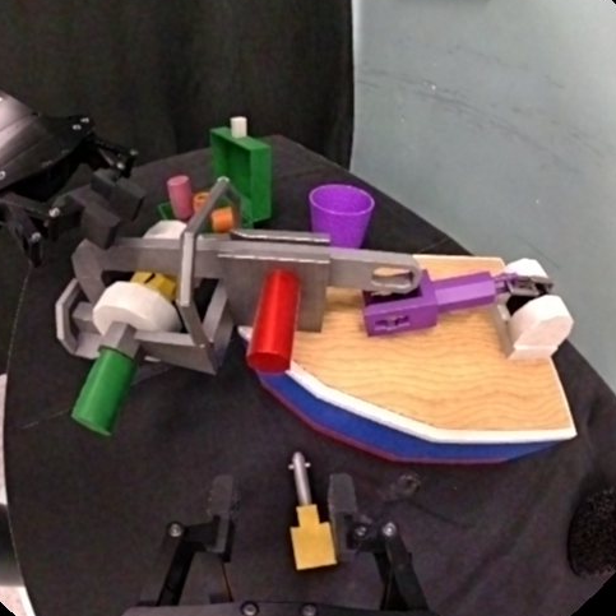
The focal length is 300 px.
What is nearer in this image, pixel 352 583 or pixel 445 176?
pixel 352 583

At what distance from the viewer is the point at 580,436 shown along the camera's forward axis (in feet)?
0.609

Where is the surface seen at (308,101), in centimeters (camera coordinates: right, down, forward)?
(0.7, -61.7, 73.7)

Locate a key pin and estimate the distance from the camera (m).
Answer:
(310, 542), 0.144 m

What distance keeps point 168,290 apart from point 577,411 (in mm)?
379

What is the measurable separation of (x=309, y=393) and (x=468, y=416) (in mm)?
86

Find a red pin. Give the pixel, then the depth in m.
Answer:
(276, 351), 0.101 m

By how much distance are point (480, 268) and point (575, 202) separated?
411 millimetres

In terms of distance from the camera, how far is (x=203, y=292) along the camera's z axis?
297 millimetres

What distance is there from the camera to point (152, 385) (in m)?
0.221

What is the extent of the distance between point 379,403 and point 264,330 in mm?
70

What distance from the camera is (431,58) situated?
1.522ft

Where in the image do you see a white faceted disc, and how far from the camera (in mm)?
(126, 309), 120 mm

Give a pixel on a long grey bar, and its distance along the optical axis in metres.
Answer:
[346,268], 0.136 metres

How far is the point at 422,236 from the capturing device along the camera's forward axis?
0.383 meters

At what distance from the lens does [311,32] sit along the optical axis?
0.560 metres

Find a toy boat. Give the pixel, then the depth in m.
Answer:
(475, 366), 0.151 m

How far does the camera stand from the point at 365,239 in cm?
37.2

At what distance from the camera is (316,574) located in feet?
0.448

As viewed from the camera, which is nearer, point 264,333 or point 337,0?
point 264,333

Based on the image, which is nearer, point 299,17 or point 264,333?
point 264,333

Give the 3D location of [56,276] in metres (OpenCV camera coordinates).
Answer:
(-0.346, -0.038, 0.303)

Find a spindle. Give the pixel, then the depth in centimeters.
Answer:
(109,388), 10.8 centimeters
